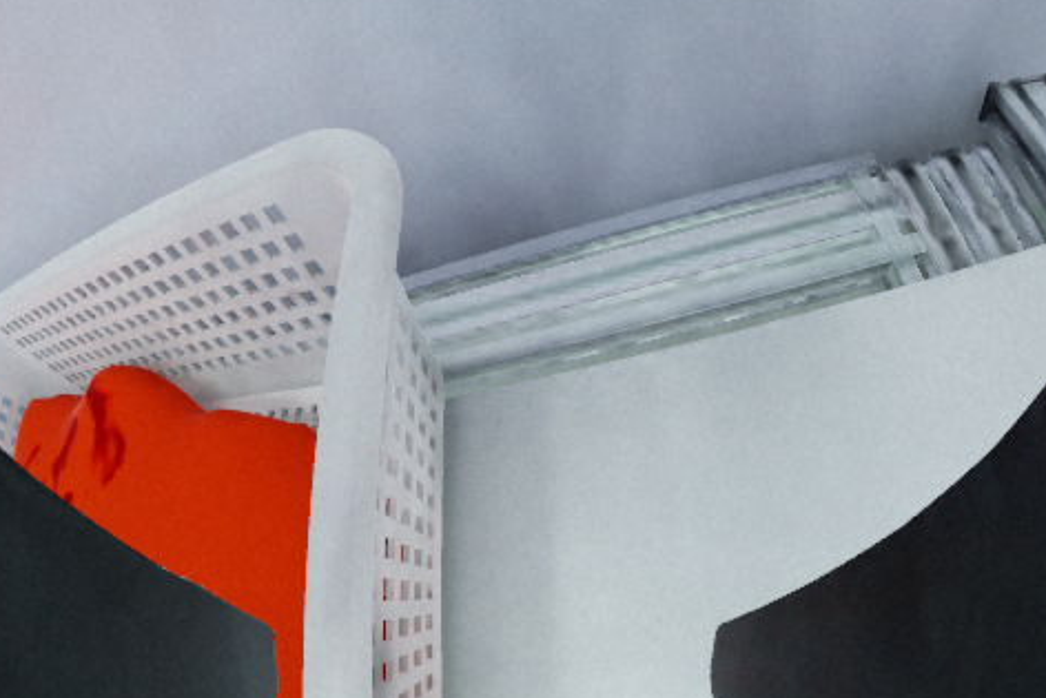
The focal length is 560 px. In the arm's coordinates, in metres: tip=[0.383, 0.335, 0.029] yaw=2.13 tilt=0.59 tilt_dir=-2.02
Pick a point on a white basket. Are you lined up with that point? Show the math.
White basket: at (346, 692)
Going straight down, the gripper lands at: (619, 597)
Gap right in the image: about -0.031 m
Gap up in the image: about -0.015 m
Image right, in the arm's axes = (cos(yaw), sin(yaw)) = (cos(2.13), sin(2.13)) = (-0.531, 0.848)
Image up, in the arm's axes = (-sin(yaw), cos(yaw)) = (-0.848, -0.531)
Move = gap right * image right + gap up * image up = -0.031 * (-0.531, 0.848) + (-0.015) * (-0.848, -0.531) = (0.029, -0.018) m
Goal = tip + move = (0.383, 0.335) + (0.029, -0.018) = (0.412, 0.317) m
Distance to move = sqrt(0.029^2 + (-0.018)^2) = 0.034 m
Lined up (within 0.02 m)? 0.034 >= 0.02, so no
